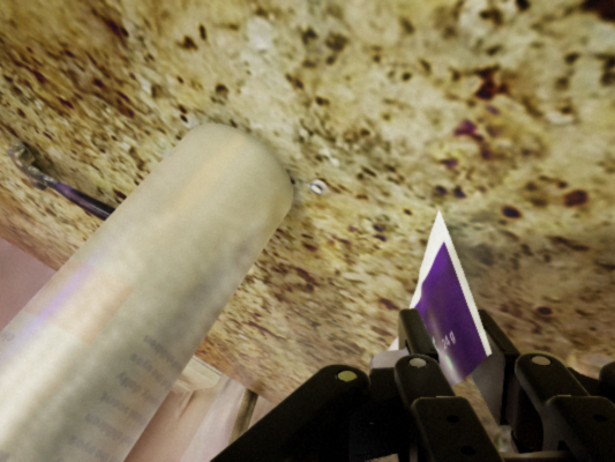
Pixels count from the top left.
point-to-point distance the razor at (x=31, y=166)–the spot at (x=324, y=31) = 238 mm
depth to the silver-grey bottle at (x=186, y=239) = 151 mm
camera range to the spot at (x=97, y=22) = 167 mm
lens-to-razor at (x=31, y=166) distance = 288 mm
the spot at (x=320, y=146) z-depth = 164 mm
